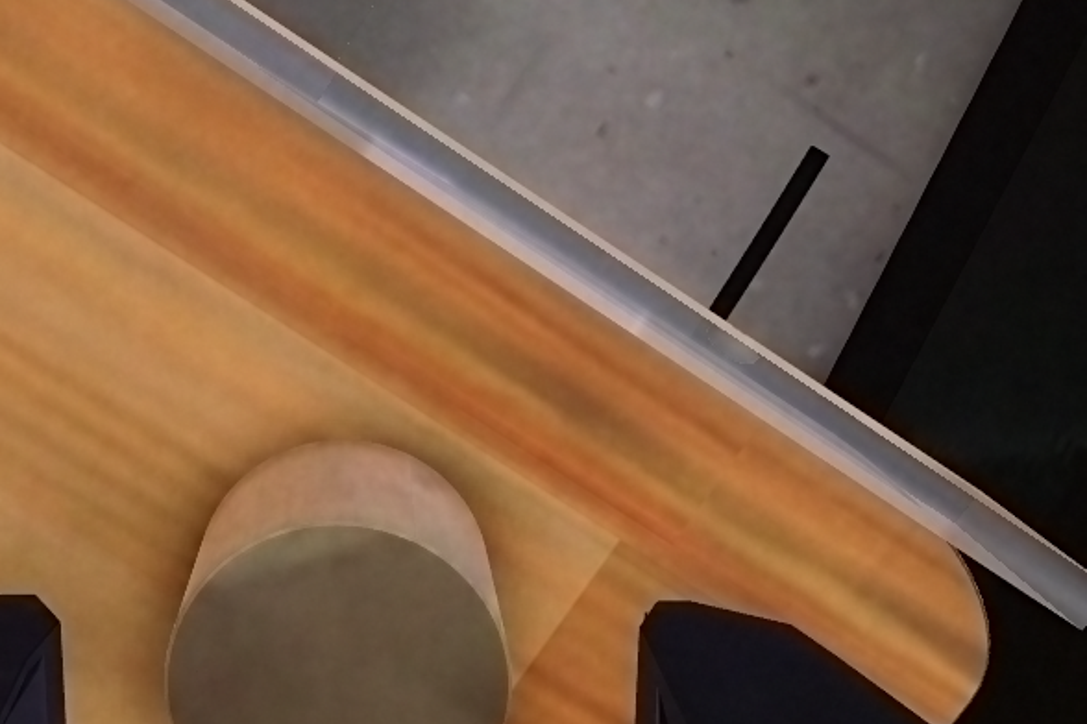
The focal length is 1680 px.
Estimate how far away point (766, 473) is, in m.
0.166
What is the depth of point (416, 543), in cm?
13.7
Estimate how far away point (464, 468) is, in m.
0.166
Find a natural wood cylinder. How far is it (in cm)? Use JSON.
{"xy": [374, 697], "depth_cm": 14.0}
